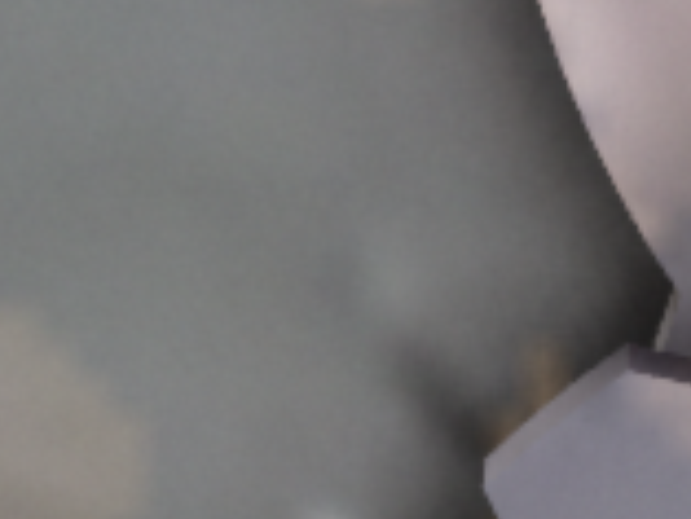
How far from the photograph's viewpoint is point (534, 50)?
7.6cm

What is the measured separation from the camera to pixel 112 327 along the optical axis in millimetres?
85

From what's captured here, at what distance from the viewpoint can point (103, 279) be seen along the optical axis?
84 millimetres

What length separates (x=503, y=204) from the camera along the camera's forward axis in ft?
0.26

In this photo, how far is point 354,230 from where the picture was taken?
0.08 metres

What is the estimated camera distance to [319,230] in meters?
0.08

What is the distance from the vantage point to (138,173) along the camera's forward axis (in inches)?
3.19

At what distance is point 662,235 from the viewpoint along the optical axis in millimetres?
77
